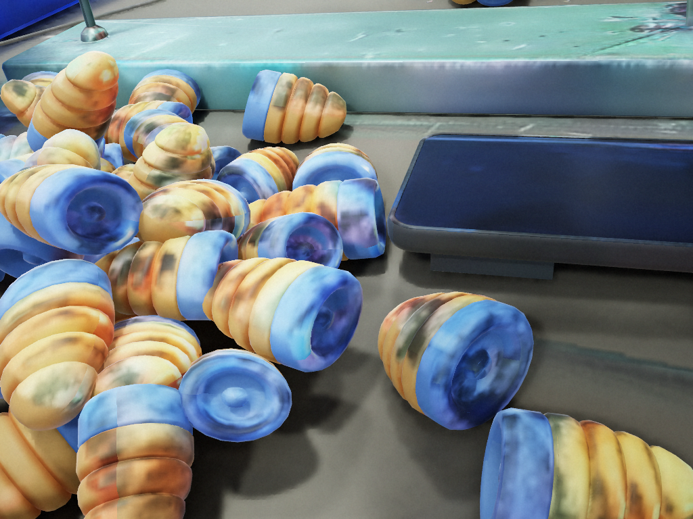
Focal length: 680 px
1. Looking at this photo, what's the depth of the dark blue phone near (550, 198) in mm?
187 mm
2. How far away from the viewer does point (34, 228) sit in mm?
147 mm
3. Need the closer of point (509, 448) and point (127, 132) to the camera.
point (509, 448)
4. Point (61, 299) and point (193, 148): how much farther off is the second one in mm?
54 mm
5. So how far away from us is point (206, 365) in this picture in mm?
131 mm
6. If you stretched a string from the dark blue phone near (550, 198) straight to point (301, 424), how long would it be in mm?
92 mm
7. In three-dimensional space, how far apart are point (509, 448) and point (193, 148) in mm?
119 mm
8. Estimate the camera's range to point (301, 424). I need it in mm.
154 mm
